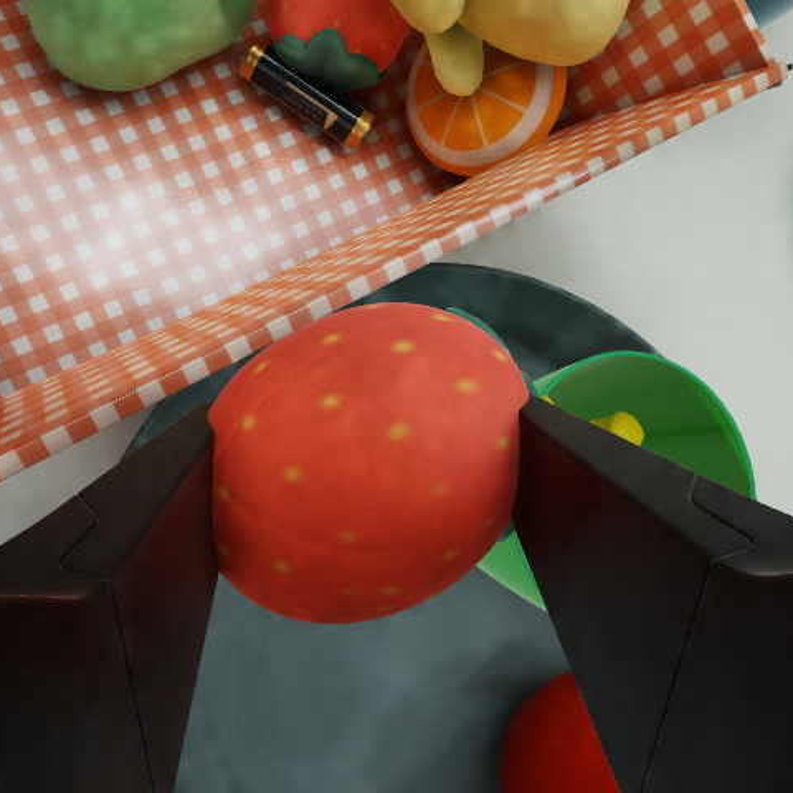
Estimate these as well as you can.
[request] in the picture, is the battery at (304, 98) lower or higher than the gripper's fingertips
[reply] higher
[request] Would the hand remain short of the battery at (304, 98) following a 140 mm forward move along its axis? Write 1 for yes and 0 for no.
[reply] 1
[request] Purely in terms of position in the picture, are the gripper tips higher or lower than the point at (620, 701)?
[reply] higher
